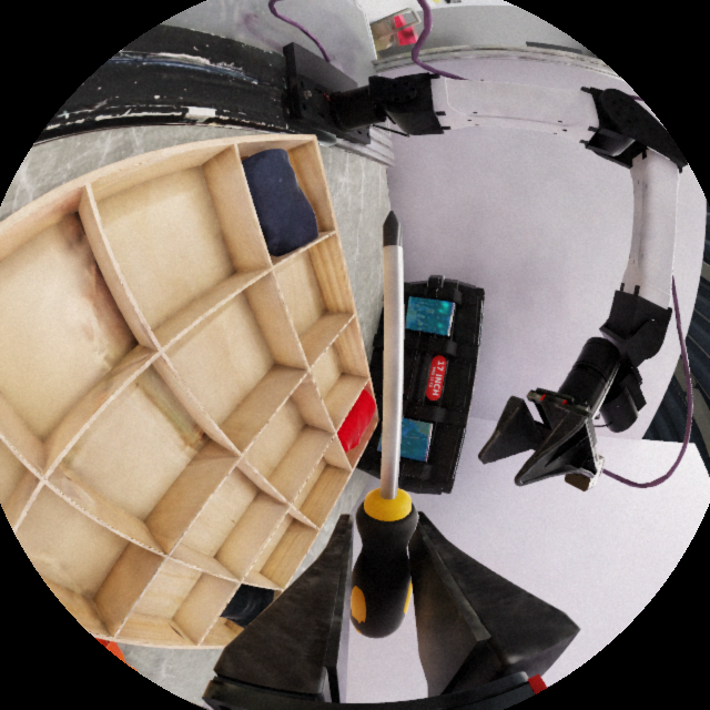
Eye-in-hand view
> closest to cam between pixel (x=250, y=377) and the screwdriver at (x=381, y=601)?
the screwdriver at (x=381, y=601)
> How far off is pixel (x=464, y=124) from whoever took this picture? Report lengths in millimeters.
Pixel (x=464, y=124) sits about 219 millimeters away.
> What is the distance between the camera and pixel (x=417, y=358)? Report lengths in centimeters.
That's 46.7 centimeters.
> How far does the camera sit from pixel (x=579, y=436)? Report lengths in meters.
It's roughly 0.169 meters from the lens.
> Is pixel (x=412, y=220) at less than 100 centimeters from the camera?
Yes
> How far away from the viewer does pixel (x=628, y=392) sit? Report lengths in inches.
Somewhere near 7.6 inches.
